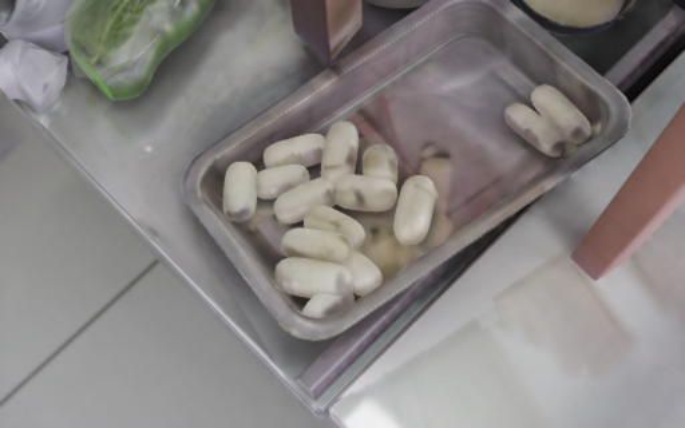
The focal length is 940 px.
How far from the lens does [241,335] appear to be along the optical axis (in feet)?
2.478

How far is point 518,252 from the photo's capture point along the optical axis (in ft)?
2.372

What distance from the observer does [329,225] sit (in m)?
0.730

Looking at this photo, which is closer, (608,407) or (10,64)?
(608,407)

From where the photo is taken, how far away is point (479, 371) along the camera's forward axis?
0.694 m

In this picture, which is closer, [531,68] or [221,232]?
[221,232]

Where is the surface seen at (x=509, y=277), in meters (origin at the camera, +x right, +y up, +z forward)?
(0.128, -0.049, 0.717)

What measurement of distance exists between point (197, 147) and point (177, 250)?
0.094 metres

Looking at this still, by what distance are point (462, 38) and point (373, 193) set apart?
0.595ft

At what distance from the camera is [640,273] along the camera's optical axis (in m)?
0.716

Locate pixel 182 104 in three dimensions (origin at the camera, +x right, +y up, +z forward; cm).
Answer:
(-14.0, 9.6, 82.2)

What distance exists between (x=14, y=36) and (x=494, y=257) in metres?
0.451

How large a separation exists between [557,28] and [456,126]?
120 millimetres

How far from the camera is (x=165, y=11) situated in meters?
0.781

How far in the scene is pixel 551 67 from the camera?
76.1 centimetres

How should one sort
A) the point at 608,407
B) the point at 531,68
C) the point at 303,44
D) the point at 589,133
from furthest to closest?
the point at 303,44
the point at 531,68
the point at 589,133
the point at 608,407

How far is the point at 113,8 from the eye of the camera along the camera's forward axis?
77.7 cm

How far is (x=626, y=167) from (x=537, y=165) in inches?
2.80

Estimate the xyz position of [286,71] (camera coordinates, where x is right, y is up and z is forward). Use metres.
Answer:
(-0.049, 0.126, 0.830)

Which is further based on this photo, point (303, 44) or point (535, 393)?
point (303, 44)

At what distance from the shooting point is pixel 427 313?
0.709 metres

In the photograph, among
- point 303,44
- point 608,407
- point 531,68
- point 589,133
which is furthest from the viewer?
point 303,44

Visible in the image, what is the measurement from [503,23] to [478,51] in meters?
0.035
